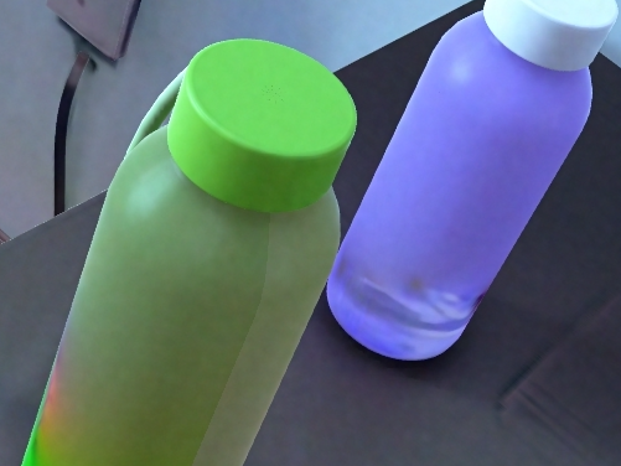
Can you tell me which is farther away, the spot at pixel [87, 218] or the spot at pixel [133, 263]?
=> the spot at pixel [87, 218]
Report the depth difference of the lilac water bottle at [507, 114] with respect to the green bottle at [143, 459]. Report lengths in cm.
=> ~6.8 centimeters
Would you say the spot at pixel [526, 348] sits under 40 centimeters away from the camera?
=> nope
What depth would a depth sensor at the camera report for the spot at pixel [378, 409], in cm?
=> ~56.2 centimeters
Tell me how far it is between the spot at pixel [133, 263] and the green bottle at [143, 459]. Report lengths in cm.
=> ~7.7 centimeters
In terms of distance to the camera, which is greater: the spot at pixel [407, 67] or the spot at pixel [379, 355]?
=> the spot at pixel [407, 67]
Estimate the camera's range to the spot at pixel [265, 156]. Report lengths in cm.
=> ~33.7 centimeters
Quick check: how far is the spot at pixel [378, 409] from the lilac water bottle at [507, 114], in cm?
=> ~15.3 centimeters
